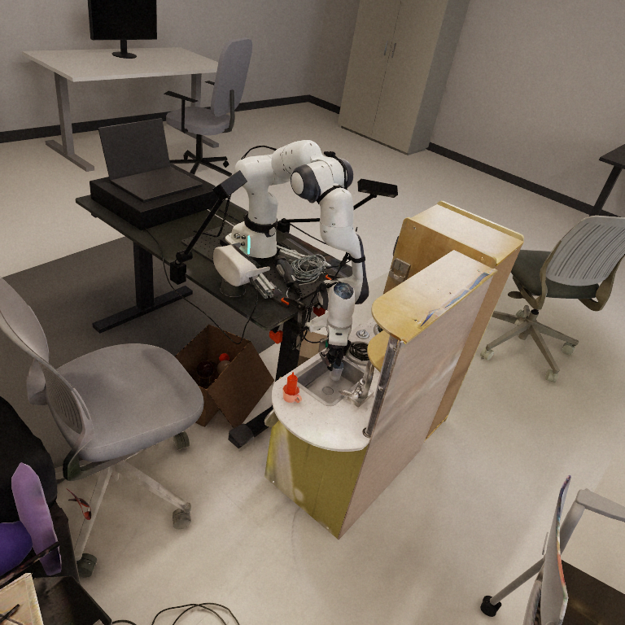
spatial distance the laptop at x=141, y=177 to the chair at x=148, y=410 = 1.20 meters
less depth (the laptop at x=141, y=177 vs the chair at x=148, y=410) = the chair
the surface at x=77, y=271–the white rounded equipment at x=229, y=260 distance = 1.68 meters
the surface at x=388, y=377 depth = 1.59 meters
the flat black box at x=104, y=193 distance from the coiled grey cable at x=321, y=264 = 1.02 meters
the coiled grey cable at x=321, y=264 observed depth = 2.13 meters
the white rounded equipment at x=229, y=260 camera range = 1.87 meters
